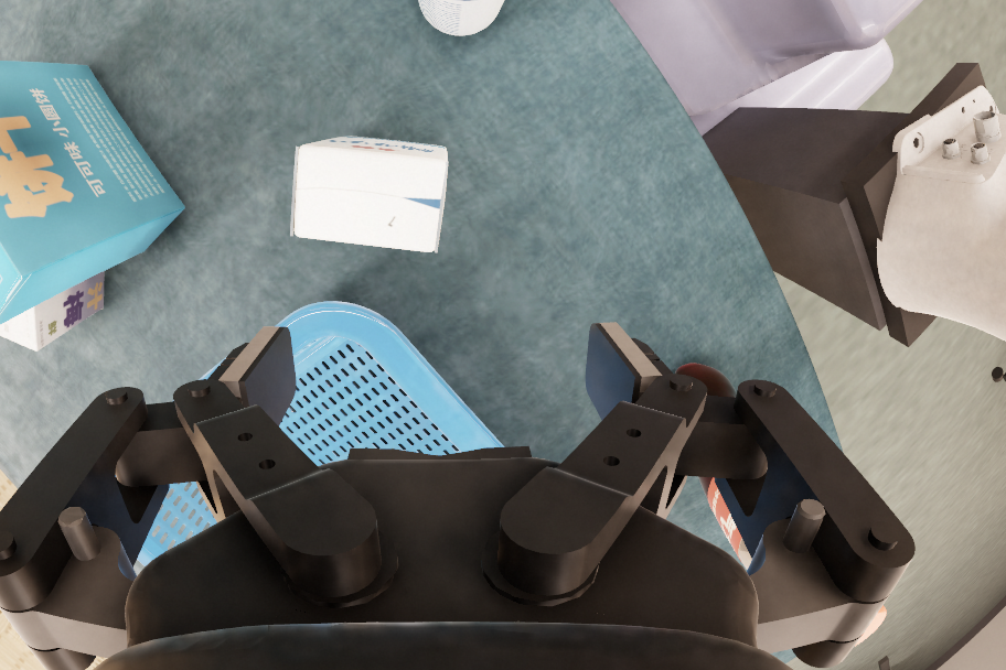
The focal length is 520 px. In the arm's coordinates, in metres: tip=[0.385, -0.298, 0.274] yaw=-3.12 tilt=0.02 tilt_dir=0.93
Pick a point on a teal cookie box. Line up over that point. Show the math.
Teal cookie box: at (4, 168)
Where the gripper would land: (444, 225)
Offset right in the image ~ -0.209 m
Offset up in the image ~ 0.063 m
Image right, in the arm's axes = (cos(yaw), sin(yaw)) = (cos(-3.12), sin(-3.12)) = (-1.000, -0.022)
Image up, in the arm's axes = (-sin(yaw), cos(yaw)) = (0.022, -1.000)
Move = offset right * image right + offset up * image up = -0.209 * (-1.000, -0.022) + 0.063 * (0.022, -1.000) = (0.210, -0.058) m
Goal = tip + move = (0.385, -0.298) + (0.210, -0.058) = (0.595, -0.356) m
Distance to move = sqrt(0.210**2 + (-0.058)**2) = 0.218 m
Already lined up (within 0.02 m)? 0.218 >= 0.02, so no
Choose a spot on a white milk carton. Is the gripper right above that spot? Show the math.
White milk carton: at (375, 207)
Where the gripper would land: (444, 225)
Offset right in the image ~ -0.028 m
Offset up in the image ~ 0.030 m
Image right, in the arm's axes = (cos(yaw), sin(yaw)) = (cos(-3.12), sin(-3.12)) = (-1.000, -0.022)
Image up, in the arm's axes = (-sin(yaw), cos(yaw)) = (0.022, -1.000)
Move = offset right * image right + offset up * image up = -0.028 * (-1.000, -0.022) + 0.030 * (0.022, -1.000) = (0.029, -0.029) m
Goal = tip + move = (0.385, -0.298) + (0.029, -0.029) = (0.414, -0.327) m
Distance to move = sqrt(0.029**2 + (-0.029)**2) = 0.041 m
Lined up (within 0.02 m)? 0.041 >= 0.02, so no
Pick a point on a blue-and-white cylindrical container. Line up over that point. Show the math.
Blue-and-white cylindrical container: at (472, 10)
Where the gripper would land: (444, 225)
Offset right in the image ~ 0.015 m
Offset up in the image ~ 0.118 m
Image right, in the arm's axes = (cos(yaw), sin(yaw)) = (cos(-3.12), sin(-3.12)) = (-1.000, -0.022)
Image up, in the arm's axes = (-sin(yaw), cos(yaw)) = (0.022, -1.000)
Move = offset right * image right + offset up * image up = 0.015 * (-1.000, -0.022) + 0.118 * (0.022, -1.000) = (-0.012, -0.118) m
Goal = tip + move = (0.385, -0.298) + (-0.012, -0.118) = (0.373, -0.416) m
Distance to move = sqrt((-0.012)**2 + (-0.118)**2) = 0.119 m
Already lined up (within 0.02 m)? 0.119 >= 0.02, so no
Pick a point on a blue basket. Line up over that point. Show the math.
Blue basket: at (314, 332)
Where the gripper would land: (444, 225)
Offset right in the image ~ -0.060 m
Offset up in the image ~ -0.027 m
Image right, in the arm's axes = (cos(yaw), sin(yaw)) = (cos(-3.12), sin(-3.12)) = (-1.000, -0.022)
Image up, in the arm's axes = (-sin(yaw), cos(yaw)) = (0.022, -1.000)
Move = offset right * image right + offset up * image up = -0.060 * (-1.000, -0.022) + (-0.027) * (0.022, -1.000) = (0.059, 0.028) m
Goal = tip + move = (0.385, -0.298) + (0.059, 0.028) = (0.444, -0.270) m
Distance to move = sqrt(0.059**2 + 0.028**2) = 0.065 m
Already lined up (within 0.02 m)? 0.065 >= 0.02, so no
